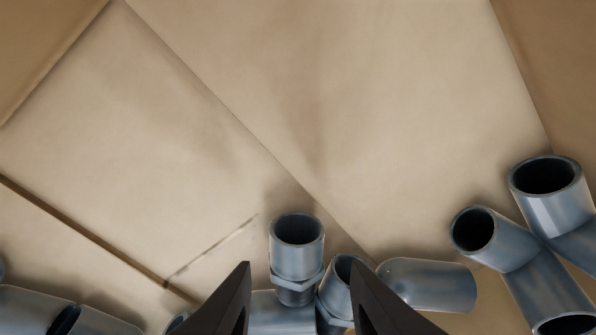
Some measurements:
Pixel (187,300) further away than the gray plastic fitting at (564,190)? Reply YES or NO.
YES
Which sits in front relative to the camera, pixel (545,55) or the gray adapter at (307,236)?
It's pixel (545,55).
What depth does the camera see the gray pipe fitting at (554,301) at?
Looks like 4.5 inches.
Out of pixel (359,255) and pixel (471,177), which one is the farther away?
Pixel (359,255) is deeper.
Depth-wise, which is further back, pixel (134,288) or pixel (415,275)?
Pixel (134,288) is further away.
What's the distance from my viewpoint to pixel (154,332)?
Its depth is about 7.2 inches.
